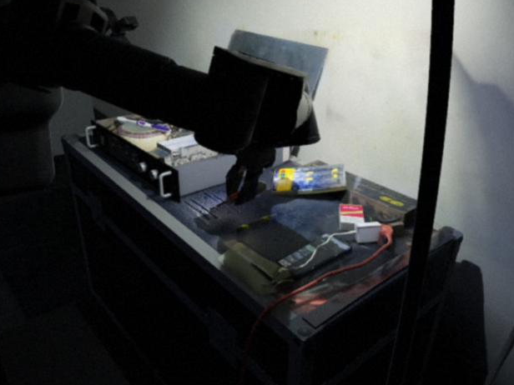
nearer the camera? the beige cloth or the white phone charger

The beige cloth.

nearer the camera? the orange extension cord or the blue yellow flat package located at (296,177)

The orange extension cord.

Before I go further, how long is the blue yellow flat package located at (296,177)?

7.7 inches.

